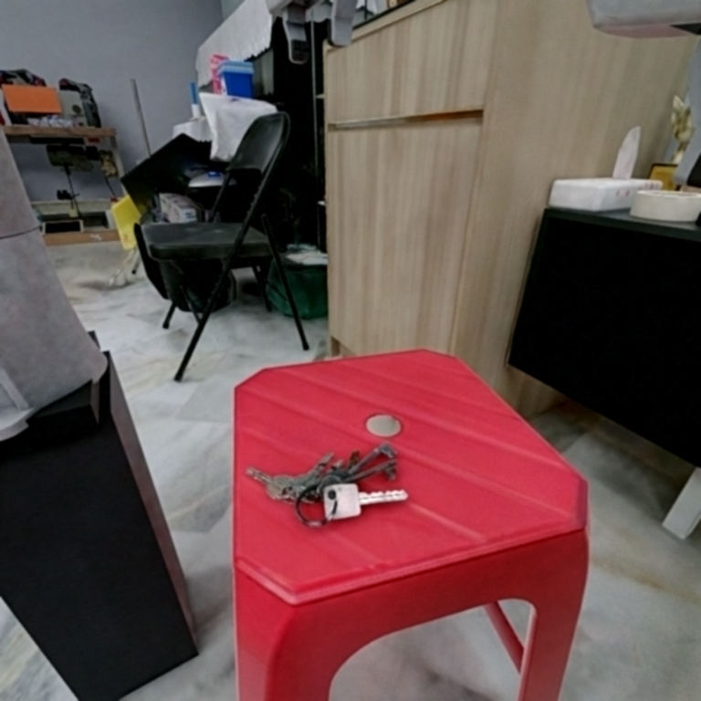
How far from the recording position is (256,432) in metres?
0.35

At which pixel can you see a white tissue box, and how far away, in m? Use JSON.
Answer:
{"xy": [564, 195], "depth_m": 0.705}

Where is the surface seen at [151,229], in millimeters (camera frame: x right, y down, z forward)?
(-664, -402, 1260)

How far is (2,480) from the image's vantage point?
0.33 meters

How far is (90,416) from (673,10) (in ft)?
1.40

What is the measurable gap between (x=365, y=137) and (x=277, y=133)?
0.40 metres

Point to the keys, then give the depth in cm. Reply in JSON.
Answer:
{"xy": [349, 505], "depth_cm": 26.3}

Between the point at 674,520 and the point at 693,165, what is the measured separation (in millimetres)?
902

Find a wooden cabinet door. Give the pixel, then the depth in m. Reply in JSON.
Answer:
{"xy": [412, 266], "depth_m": 0.852}

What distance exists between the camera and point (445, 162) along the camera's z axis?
69.7 cm

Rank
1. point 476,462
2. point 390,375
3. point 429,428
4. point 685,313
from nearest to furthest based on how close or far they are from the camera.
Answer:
point 476,462
point 429,428
point 390,375
point 685,313

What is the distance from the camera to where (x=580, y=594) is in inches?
11.79

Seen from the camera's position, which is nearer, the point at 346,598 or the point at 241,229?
the point at 346,598

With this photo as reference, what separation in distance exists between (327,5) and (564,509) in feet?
6.45

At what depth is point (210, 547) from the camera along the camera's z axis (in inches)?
28.48

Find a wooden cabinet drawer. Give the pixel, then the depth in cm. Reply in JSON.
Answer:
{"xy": [445, 73], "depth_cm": 65.3}

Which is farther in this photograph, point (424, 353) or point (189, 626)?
point (189, 626)

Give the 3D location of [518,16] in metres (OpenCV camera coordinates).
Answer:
(0.243, -0.480, 0.545)

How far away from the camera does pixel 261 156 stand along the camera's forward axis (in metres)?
1.25

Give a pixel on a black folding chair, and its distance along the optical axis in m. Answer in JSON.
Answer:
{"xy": [275, 129], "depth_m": 1.194}

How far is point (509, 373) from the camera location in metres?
0.93

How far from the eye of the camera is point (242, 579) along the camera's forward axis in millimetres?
237
